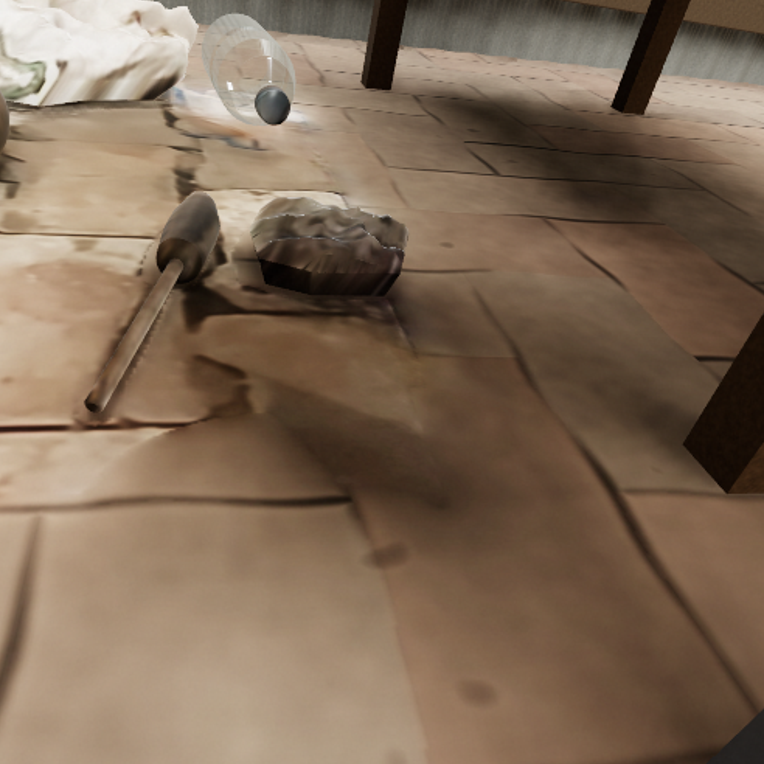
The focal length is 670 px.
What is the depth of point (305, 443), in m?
0.29
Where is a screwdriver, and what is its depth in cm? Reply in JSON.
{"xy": [202, 219], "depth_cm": 40.8}
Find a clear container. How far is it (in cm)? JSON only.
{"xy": [235, 75], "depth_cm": 62.2}
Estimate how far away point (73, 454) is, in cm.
27.0
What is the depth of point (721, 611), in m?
0.24
